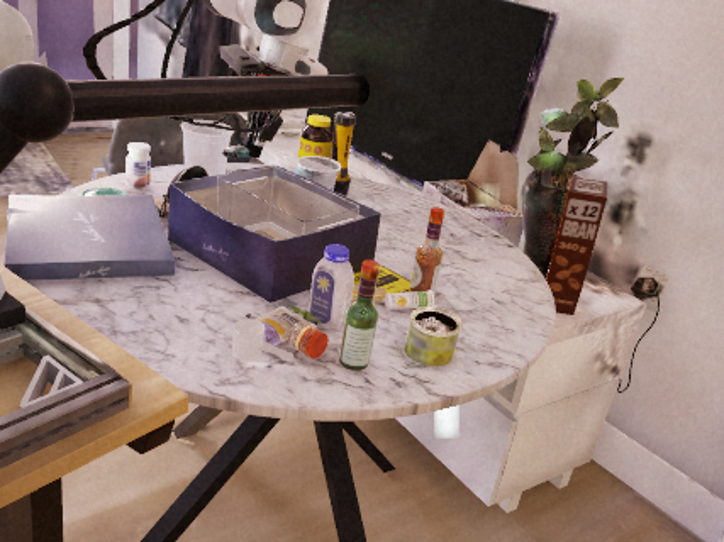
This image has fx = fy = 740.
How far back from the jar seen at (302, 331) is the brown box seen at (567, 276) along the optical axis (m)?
0.55 m

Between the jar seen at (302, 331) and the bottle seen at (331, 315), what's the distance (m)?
0.10 m

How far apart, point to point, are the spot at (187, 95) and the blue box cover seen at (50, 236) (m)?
0.89 m

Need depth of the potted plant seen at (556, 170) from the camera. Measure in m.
1.74 m

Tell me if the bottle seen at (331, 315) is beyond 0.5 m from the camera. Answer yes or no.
yes

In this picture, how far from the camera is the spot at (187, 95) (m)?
0.55 m

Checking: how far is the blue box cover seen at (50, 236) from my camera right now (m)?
1.33 m

